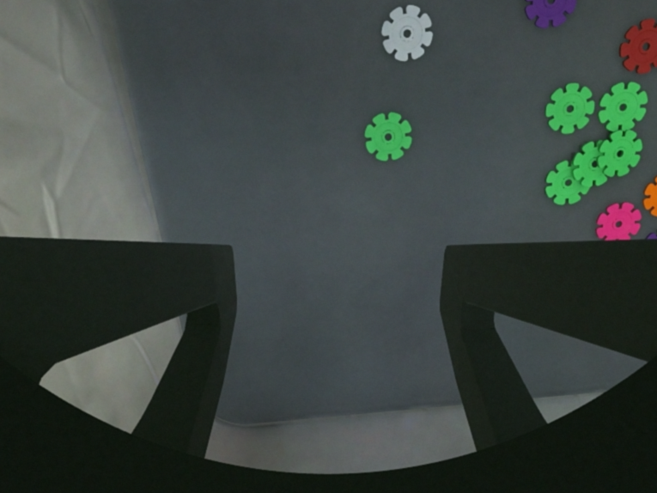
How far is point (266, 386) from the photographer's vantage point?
384 millimetres

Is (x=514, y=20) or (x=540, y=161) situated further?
(x=540, y=161)

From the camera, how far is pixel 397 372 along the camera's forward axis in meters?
0.382

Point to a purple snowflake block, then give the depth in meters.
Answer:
(539, 9), 0.292 meters

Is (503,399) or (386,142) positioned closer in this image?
(503,399)

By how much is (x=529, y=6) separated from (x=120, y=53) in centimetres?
25.9

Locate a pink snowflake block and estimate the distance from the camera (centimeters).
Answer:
(611, 217), 33.9 centimeters

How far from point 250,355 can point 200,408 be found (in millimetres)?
311

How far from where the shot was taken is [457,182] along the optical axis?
0.330 metres

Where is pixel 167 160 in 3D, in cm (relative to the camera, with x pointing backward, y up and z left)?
(-32.1, 5.9, 11.1)

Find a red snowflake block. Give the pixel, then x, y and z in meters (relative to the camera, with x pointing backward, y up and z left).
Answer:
(649,36), at (-0.298, 0.134, -0.205)

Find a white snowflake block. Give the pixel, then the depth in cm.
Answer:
[415, 51], 29.9 cm

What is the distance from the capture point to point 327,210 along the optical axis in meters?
0.335

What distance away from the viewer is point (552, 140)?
0.321 m

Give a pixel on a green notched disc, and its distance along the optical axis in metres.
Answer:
(565, 173), 0.327 metres

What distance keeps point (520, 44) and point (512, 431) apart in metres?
0.297

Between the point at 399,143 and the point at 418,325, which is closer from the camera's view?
the point at 399,143

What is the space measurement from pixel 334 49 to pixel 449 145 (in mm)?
100

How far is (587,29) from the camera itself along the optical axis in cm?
29.8

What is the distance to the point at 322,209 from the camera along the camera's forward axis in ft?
1.098

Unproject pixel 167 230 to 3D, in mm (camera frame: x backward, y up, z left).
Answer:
(-338, 12, 117)

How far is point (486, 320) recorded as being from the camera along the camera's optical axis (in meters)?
0.081
